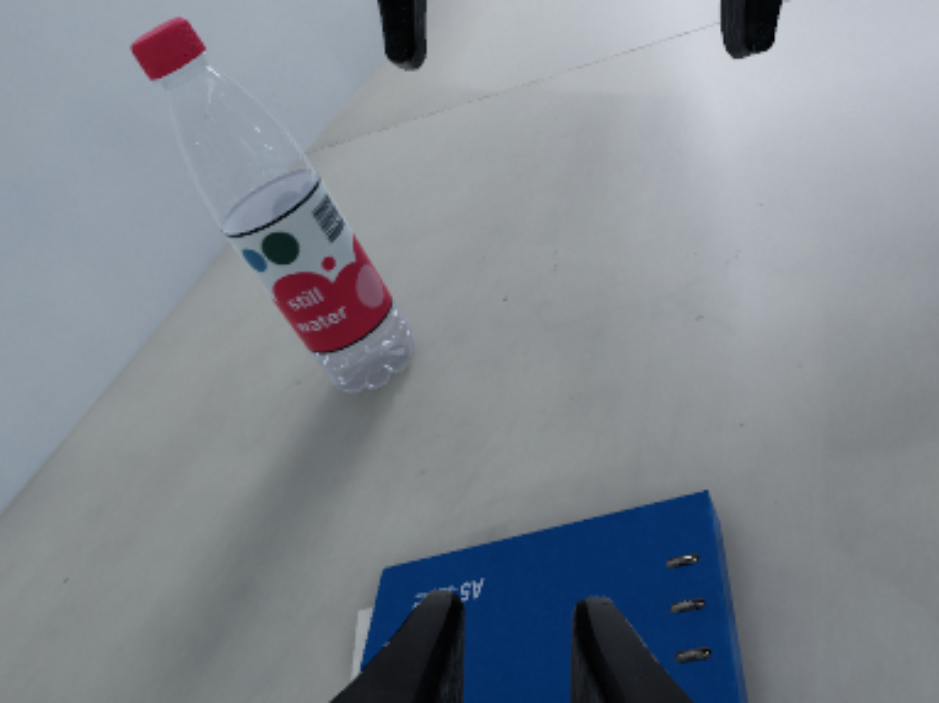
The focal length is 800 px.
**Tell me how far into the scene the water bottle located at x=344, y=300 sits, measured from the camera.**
46.2 cm

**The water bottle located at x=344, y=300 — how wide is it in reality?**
6.0 cm

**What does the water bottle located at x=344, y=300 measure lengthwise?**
20.3 cm

